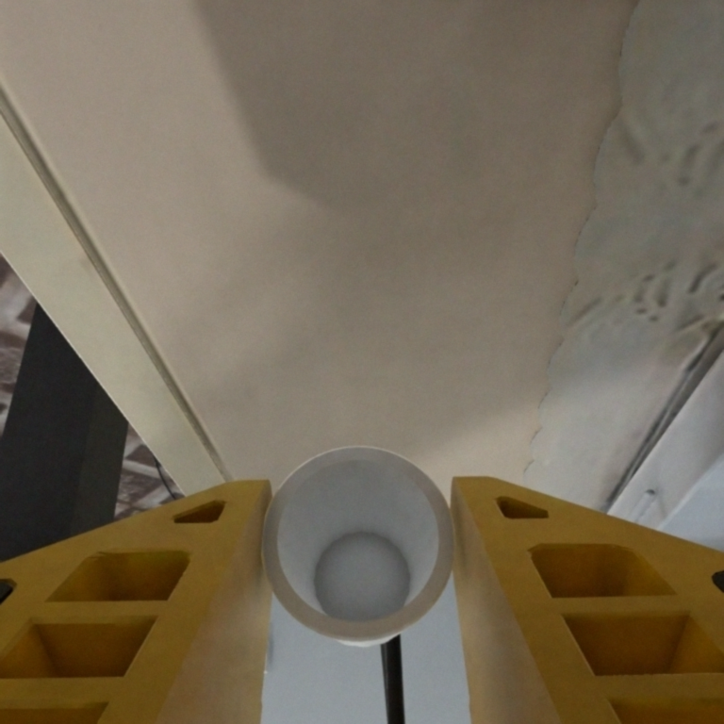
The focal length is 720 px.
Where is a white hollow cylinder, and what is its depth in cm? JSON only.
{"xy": [388, 537], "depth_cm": 11.9}
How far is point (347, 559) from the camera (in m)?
0.118
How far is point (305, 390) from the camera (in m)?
0.154
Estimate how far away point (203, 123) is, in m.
0.096
